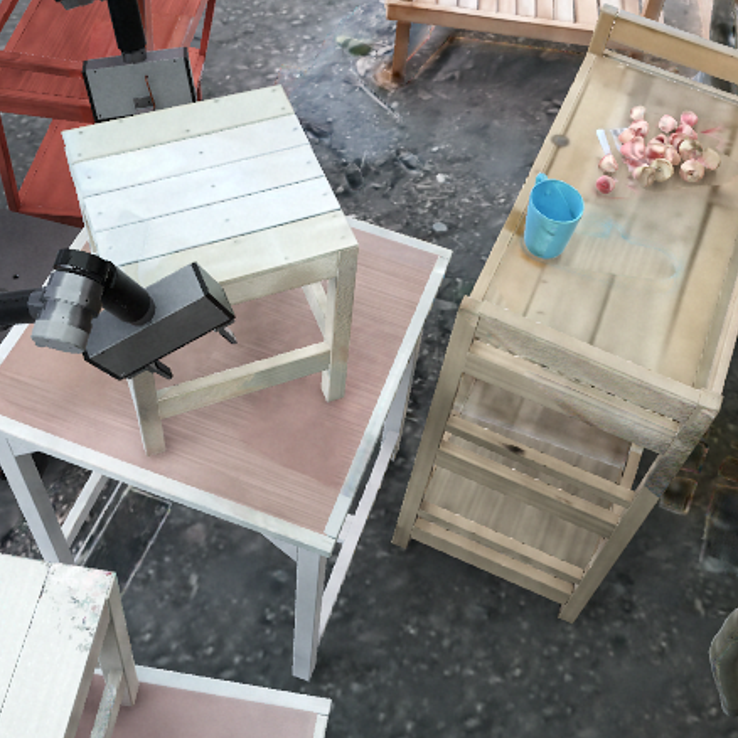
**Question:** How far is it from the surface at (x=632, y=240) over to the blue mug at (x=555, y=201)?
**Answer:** 0.5 ft

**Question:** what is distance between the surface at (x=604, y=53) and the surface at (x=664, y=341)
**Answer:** 2.2 ft

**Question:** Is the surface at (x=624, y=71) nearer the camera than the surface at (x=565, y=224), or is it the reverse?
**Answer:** the surface at (x=565, y=224)

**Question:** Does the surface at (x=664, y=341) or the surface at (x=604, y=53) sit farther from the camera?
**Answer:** the surface at (x=604, y=53)

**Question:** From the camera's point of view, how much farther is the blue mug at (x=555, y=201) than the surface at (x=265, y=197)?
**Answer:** 1.2 ft

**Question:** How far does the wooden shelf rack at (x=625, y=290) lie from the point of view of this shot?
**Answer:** 5.7 ft

